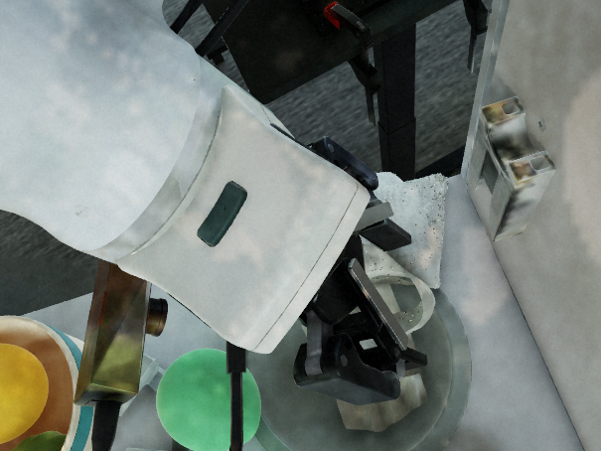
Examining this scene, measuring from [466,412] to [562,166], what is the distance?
0.597 feet

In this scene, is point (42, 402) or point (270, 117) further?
point (42, 402)

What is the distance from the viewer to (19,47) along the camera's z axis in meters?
0.13

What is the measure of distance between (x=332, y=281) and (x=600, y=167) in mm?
126

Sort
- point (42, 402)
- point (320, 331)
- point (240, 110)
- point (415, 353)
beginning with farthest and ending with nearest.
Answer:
1. point (42, 402)
2. point (415, 353)
3. point (320, 331)
4. point (240, 110)

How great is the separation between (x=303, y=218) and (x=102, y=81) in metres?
0.07

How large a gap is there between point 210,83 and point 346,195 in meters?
0.07

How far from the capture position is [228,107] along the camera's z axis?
17.8 cm

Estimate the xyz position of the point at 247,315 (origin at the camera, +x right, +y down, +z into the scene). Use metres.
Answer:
(-0.016, 0.027, 0.154)

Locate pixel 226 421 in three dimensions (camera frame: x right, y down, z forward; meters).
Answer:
(-0.045, 0.119, 0.311)

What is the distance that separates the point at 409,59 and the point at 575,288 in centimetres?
87.4

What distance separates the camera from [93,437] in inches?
9.16

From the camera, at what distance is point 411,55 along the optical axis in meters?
1.04

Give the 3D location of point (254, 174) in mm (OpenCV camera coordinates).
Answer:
(-15, -16, 165)

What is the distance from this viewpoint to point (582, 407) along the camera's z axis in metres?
0.30

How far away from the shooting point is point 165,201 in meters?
0.17

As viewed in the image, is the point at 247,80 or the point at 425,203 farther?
the point at 247,80

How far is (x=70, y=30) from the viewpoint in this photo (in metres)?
0.14

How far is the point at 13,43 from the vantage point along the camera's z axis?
12.9 cm

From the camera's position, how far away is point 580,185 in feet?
0.73

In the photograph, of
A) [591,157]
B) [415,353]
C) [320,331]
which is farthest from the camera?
[415,353]

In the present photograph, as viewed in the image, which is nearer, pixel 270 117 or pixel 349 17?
pixel 270 117

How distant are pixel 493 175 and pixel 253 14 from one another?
0.75m
